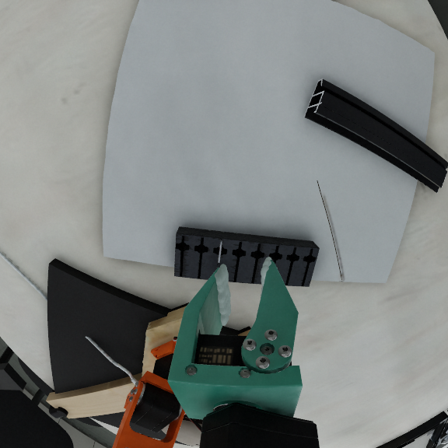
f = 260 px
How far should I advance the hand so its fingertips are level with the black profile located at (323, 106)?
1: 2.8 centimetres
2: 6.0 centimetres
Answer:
2
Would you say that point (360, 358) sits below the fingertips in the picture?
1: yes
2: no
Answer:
1
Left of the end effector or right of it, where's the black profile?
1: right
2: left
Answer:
1
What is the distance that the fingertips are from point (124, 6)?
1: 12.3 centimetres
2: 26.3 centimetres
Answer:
2
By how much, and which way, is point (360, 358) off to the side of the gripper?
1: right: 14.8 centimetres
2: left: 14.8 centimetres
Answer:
1
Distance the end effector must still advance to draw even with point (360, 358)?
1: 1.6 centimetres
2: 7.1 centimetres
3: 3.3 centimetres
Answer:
2
